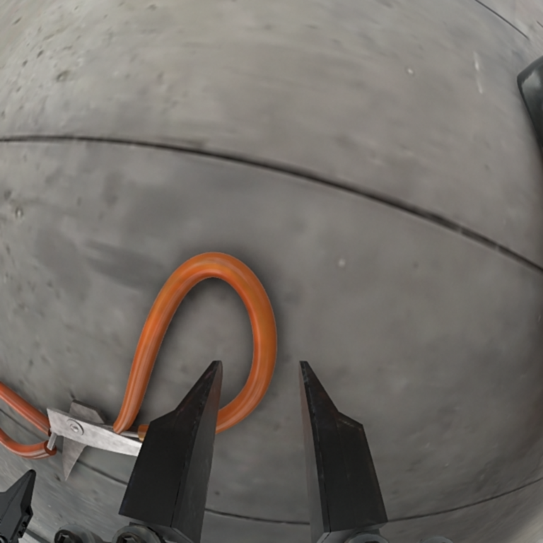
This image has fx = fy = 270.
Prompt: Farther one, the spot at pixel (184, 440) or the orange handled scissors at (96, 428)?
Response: the orange handled scissors at (96, 428)

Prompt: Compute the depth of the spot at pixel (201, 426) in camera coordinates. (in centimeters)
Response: roughly 5.9 cm

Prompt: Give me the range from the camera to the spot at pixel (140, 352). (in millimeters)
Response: roughly 95 mm

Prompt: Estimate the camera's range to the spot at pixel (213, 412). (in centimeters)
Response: roughly 7.2 cm

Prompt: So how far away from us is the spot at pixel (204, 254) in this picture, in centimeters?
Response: roughly 9.3 cm

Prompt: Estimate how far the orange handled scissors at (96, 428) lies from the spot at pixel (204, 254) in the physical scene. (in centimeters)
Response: roughly 10.5 cm

